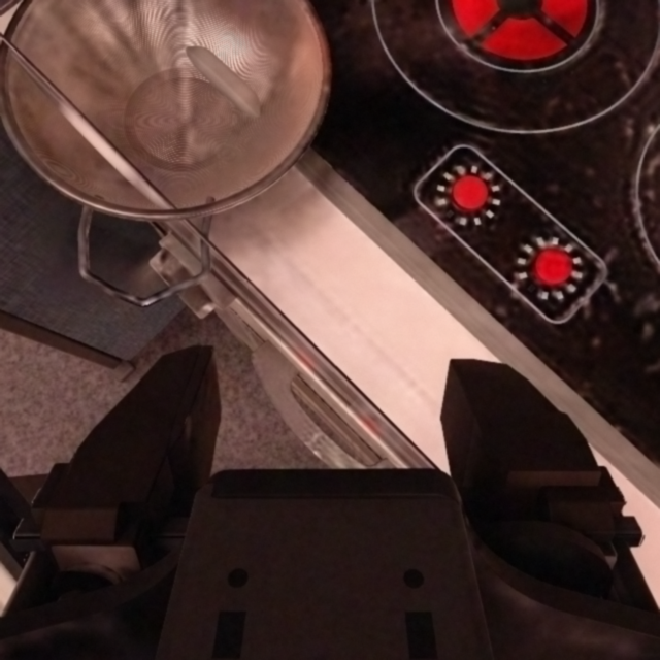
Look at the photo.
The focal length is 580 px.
further back: pixel (x=513, y=489) or pixel (x=221, y=299): pixel (x=221, y=299)
pixel (x=345, y=54) distance from viewpoint: 8 inches
pixel (x=330, y=452) or pixel (x=574, y=276) nearer camera: pixel (x=574, y=276)
range to pixel (x=396, y=238): 8 inches
pixel (x=392, y=193) depth (from camera): 8 inches
direct distance pixel (x=221, y=299)–pixel (x=345, y=54): 4 inches
est. distance pixel (x=513, y=489) to pixel (x=396, y=238): 5 inches
